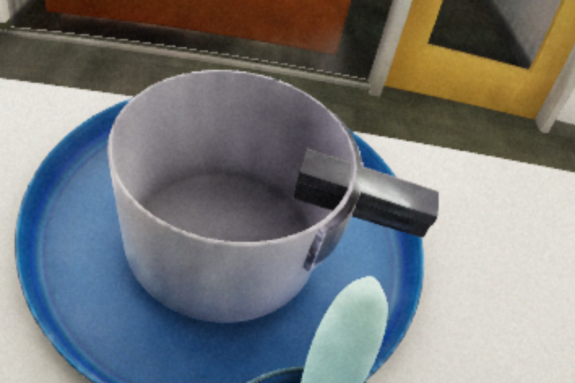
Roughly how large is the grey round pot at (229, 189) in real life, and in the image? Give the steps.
Real size ~ 12.7 cm
Edge pixels: (123, 242), (349, 131)
Size in pixels = sqrt((349 - 123)**2 + (242 - 131)**2) = 252 px
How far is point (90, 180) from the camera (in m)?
0.32
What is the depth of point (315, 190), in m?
0.24
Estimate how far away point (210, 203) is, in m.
0.31
